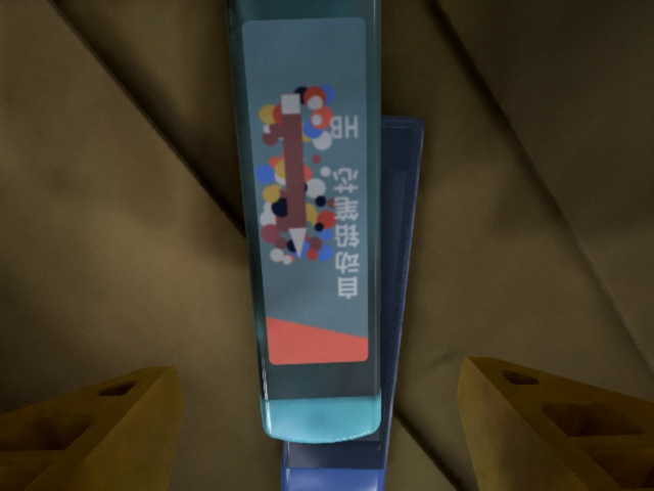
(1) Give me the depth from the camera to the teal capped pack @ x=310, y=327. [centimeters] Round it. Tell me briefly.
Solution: Roughly 11 cm.
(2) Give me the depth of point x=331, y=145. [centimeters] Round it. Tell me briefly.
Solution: Roughly 9 cm.
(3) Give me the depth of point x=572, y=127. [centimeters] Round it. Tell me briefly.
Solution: Roughly 11 cm.
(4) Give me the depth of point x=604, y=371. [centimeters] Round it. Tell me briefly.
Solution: Roughly 14 cm.
